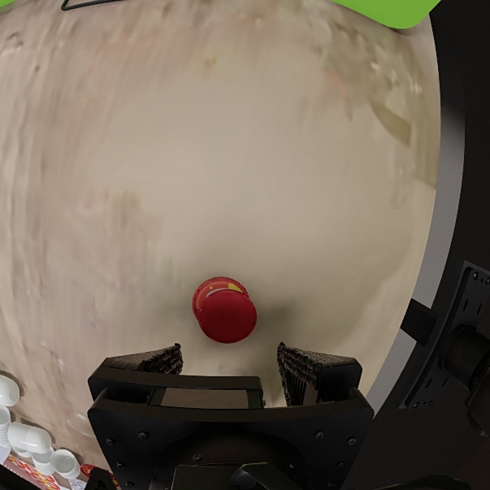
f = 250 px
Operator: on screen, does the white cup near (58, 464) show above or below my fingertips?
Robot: The white cup near (58, 464) appears below the fingertips in the photo.
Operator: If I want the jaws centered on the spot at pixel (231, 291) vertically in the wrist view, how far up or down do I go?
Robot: Roughly 3.6 cm up.
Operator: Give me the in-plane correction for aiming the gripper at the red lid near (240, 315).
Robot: Shift 0.8 cm to the right and 1.3 cm up.
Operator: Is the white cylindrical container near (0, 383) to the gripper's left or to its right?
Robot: Left, no doubt.
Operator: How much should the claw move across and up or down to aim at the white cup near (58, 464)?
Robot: I'd say 28.6 cm to the left and 28.4 cm down.
